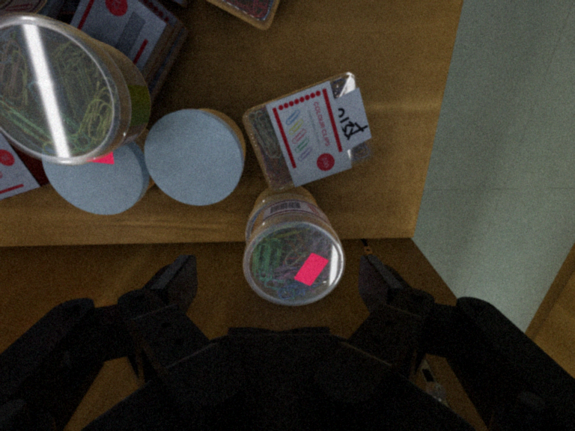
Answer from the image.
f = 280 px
A straight line from the clear paper clip tub near 285,208 to the spot at pixel 541,253 would be 183.4 cm long.
In this image, the depth of the spot at pixel 47,2 is roughly 13.4 cm.
The distance from the camera to the spot at pixel 143,253 is 23.9 cm.
Subtracting the depth of the spot at pixel 460,351 from that of the spot at pixel 510,199 gives 119.9 cm.
From the viewpoint of this photo, the clear paper clip tub near 285,208 is 17.0 cm away.
In camera coordinates, the spot at pixel 541,253 has a depth of 143.9 cm.
